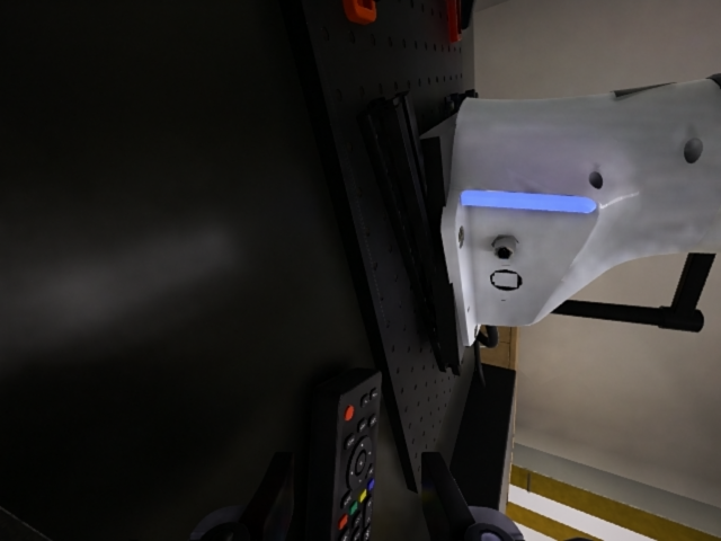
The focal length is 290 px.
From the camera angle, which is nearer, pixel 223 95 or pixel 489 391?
pixel 223 95

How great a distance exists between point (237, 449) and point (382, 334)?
0.12m

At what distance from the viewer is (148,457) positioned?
0.10m

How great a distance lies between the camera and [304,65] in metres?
0.14

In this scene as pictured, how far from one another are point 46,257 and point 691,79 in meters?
1.88

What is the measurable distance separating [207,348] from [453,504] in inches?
3.83

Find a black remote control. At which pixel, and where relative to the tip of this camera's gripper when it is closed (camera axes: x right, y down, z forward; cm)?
(336,475), offset (-1.2, 2.6, 3.8)

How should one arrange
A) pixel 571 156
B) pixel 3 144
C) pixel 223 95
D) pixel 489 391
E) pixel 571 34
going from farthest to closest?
pixel 571 34 > pixel 489 391 > pixel 571 156 > pixel 223 95 > pixel 3 144

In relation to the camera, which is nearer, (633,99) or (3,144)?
(3,144)

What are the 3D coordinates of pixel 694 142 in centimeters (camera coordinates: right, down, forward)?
(18.1, -6.9, 16.0)

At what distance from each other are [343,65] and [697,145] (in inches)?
7.71

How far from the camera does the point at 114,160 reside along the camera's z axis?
8.5 centimetres

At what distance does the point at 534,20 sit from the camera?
1.30 metres

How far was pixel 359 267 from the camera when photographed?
18.9 cm

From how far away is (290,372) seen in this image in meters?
0.15

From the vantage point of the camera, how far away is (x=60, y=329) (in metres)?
0.08

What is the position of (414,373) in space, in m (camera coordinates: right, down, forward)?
(0.051, 0.099, 0.283)

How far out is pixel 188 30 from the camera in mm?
99
